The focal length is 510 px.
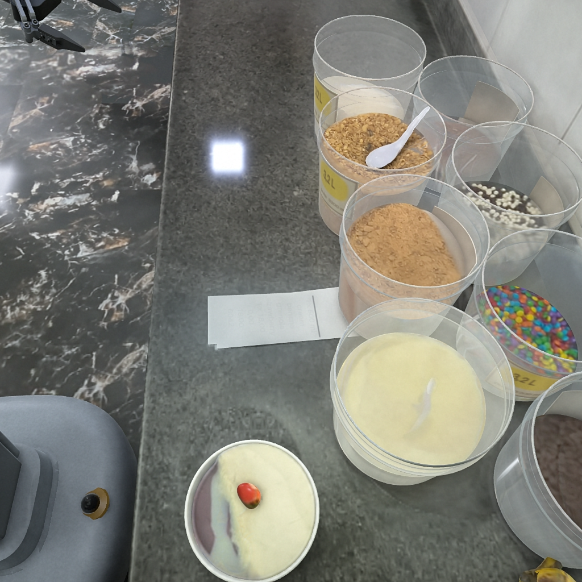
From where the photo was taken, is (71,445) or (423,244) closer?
(423,244)

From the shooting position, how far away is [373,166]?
0.72 m

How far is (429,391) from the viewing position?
1.895 ft

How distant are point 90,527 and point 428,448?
87.4 cm

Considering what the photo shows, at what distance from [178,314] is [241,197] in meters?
0.24

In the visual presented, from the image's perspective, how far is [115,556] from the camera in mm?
1121

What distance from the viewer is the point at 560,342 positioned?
67.4 cm

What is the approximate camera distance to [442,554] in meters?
0.56

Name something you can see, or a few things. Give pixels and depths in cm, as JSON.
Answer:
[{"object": "white paper strip", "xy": [311, 311], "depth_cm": 72.4}, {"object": "white plastic spoon", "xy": [378, 159], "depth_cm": 72.7}, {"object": "small red fruit", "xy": [247, 498], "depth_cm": 51.8}, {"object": "small white cup", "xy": [242, 536], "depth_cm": 50.9}]

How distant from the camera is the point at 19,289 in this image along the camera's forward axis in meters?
1.75

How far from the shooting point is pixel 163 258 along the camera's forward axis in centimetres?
77.1

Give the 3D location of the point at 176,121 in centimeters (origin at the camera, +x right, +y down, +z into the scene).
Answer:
(-21.1, -31.2, 94.4)

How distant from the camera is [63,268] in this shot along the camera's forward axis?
1806 mm

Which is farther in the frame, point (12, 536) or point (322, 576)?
point (12, 536)

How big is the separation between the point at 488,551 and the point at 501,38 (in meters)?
0.81

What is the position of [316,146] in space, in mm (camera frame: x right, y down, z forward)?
(45, -257, 916)

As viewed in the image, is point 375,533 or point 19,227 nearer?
point 375,533

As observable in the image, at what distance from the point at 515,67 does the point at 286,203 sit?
0.44 metres
